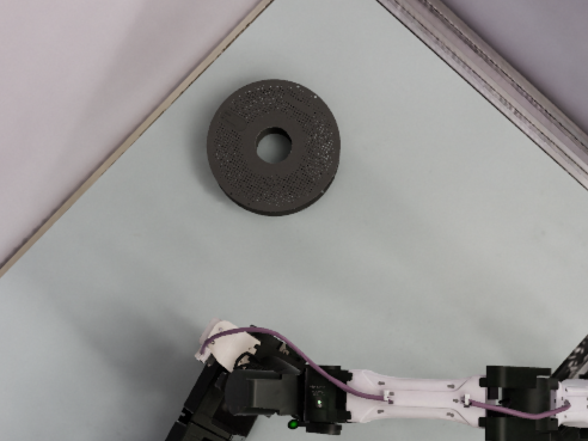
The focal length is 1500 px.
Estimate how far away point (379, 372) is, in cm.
225.2
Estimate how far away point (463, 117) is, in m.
2.326
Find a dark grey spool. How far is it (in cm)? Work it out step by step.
Location: (293, 171)
Endpoints: (273, 78), (273, 216)
Size in pixels = 216 − 78 = 138 px
Physical size ≈ 21.2 cm
Depth = focal length × physical size ÷ size in pixels = 1500 × 21.2 ÷ 138 = 230.4 cm
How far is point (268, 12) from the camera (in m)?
2.355
